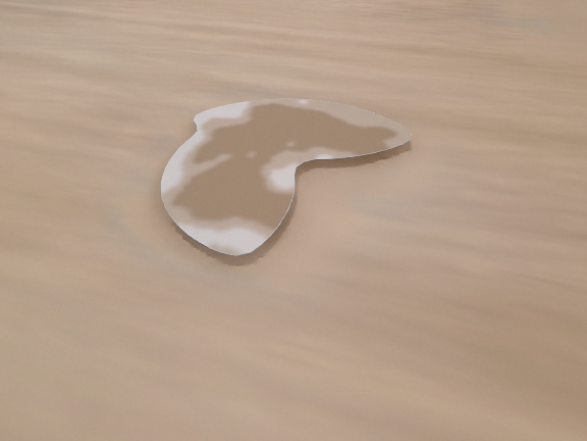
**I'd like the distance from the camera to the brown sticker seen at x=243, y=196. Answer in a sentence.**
The depth is 92 mm.

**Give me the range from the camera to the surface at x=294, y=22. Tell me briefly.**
184 mm from the camera.

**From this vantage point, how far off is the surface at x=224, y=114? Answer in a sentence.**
The surface at x=224, y=114 sits about 120 mm away.

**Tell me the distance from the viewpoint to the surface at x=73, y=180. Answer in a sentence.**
I'd estimate 103 mm.

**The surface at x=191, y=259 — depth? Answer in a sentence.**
It's 82 mm away.

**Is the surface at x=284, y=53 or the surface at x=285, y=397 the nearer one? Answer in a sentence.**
The surface at x=285, y=397 is closer to the camera.

